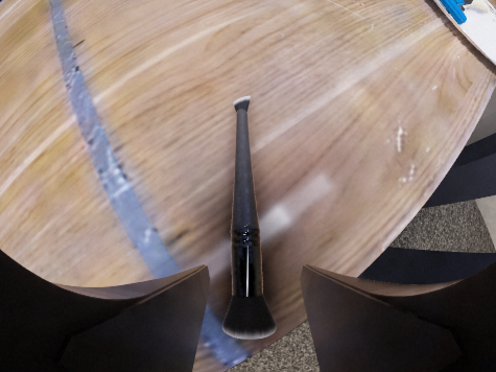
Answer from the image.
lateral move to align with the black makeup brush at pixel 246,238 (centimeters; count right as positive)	-0.4
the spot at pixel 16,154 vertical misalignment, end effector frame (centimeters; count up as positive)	3.5
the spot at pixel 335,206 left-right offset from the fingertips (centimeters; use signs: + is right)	5.3
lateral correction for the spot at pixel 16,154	left
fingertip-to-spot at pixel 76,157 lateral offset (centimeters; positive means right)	-13.4
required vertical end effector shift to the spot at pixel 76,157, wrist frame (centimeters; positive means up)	3.0
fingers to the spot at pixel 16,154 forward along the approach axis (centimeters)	6.6
